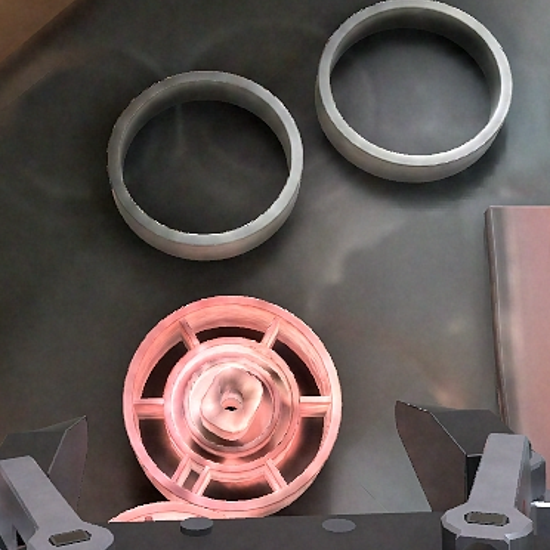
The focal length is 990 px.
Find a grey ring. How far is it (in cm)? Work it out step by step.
Pixel: (462, 30)
Edges: (315, 90), (513, 90)
Size in the image = 513 - 315 = 198 px
Physical size ~ 5.7 cm
Distance from the camera = focal length * physical size / size in the image = 990 * 5.7 / 198 = 28.5 cm
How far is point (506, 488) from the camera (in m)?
0.132
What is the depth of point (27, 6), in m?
0.300
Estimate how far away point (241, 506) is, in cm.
23.9
